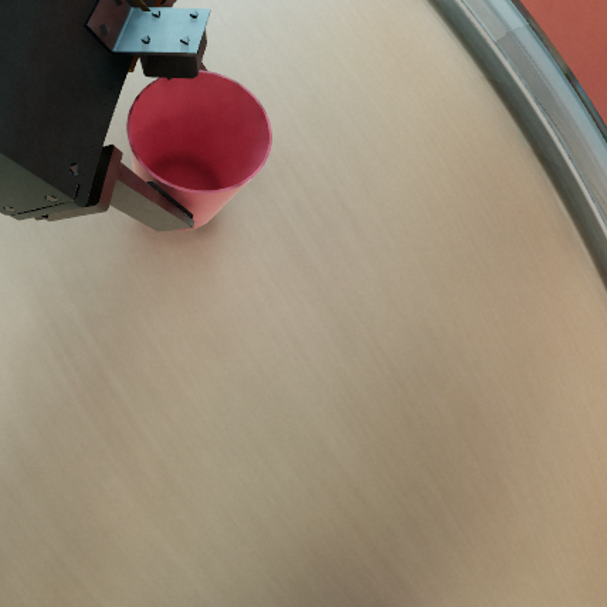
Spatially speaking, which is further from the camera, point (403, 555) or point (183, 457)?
point (403, 555)

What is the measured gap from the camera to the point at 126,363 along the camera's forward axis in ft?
0.854

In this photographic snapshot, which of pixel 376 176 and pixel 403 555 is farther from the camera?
pixel 376 176

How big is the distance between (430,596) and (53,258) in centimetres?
36.1

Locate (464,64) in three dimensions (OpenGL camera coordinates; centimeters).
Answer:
(18.0, 27.0, -44.9)

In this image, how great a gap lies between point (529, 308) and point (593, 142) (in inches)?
9.34

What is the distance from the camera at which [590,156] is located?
0.439 metres

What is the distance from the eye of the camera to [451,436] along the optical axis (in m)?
0.335

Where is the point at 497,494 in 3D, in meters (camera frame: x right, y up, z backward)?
(0.161, -0.162, -0.341)

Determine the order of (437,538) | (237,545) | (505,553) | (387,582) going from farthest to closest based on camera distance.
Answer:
1. (505,553)
2. (437,538)
3. (387,582)
4. (237,545)

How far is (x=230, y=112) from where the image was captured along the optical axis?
0.254 meters

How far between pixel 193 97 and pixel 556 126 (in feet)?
1.371

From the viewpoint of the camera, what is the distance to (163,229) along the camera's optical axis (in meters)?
0.237

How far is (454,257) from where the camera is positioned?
374 mm

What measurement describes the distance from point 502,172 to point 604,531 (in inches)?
16.21

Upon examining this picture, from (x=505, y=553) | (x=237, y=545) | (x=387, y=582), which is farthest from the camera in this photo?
(x=505, y=553)

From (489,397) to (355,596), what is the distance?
0.633 ft

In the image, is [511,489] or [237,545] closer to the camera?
[237,545]

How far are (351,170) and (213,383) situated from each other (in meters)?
0.195

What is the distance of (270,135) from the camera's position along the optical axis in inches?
9.19

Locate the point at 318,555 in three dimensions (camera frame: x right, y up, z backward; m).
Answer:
(0.008, -0.169, -0.277)

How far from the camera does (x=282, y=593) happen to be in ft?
0.859

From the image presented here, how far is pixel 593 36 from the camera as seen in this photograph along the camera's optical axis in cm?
37.1
